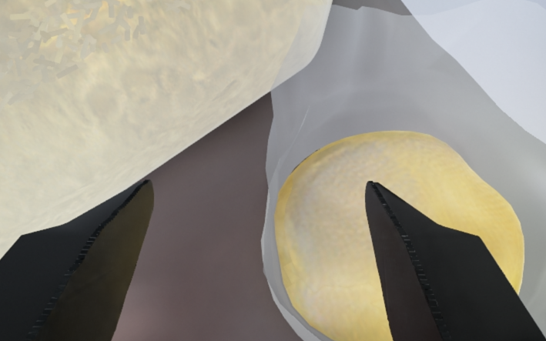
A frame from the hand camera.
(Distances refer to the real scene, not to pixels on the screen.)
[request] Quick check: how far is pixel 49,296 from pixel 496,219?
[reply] 20.0 centimeters.
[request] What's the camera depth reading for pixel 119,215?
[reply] 9.2 centimeters.
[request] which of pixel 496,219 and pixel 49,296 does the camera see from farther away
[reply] Pixel 496,219.
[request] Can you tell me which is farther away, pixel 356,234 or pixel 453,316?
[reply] Pixel 356,234.
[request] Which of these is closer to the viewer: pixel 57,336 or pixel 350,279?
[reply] Pixel 57,336.
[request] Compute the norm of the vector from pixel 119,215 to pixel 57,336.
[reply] 2.9 centimeters.
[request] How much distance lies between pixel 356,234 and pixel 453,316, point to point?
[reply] 15.0 centimeters.
